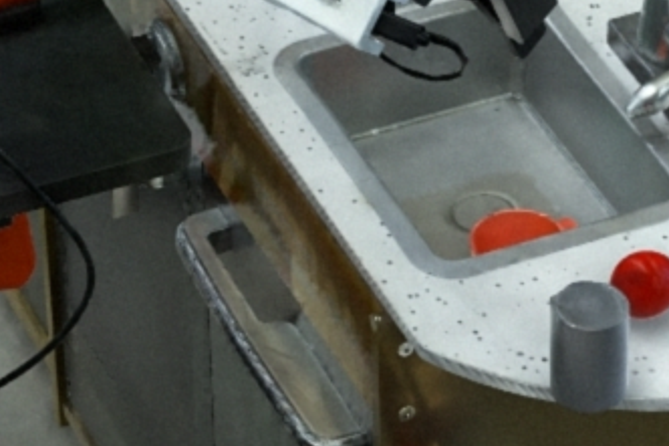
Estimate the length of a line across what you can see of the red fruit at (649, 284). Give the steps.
True span ≈ 3.7 cm
Endpoints: (631, 254), (664, 310)
Apparent span = √((664 - 631)² + (310 - 254)²) = 65 px
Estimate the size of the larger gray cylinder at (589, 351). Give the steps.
True span ≈ 7.4 cm
Endpoints: (589, 281), (589, 413)
Apparent span = 413 - 281 = 132 px
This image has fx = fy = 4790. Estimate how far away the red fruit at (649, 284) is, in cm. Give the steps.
Depth = focal length · true span / apparent span = 4790 · 3.7 / 65 = 272.7 cm
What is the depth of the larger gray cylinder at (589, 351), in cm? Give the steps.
Depth = focal length · true span / apparent span = 4790 · 7.4 / 132 = 268.5 cm
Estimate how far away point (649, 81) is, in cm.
284.3
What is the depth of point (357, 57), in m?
2.936
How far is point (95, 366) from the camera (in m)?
3.384
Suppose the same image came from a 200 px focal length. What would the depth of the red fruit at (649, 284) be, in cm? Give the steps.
Depth = focal length · true span / apparent span = 200 · 3.7 / 65 = 11.4 cm
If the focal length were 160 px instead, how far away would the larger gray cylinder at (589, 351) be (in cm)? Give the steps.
Depth = focal length · true span / apparent span = 160 · 7.4 / 132 = 9.0 cm
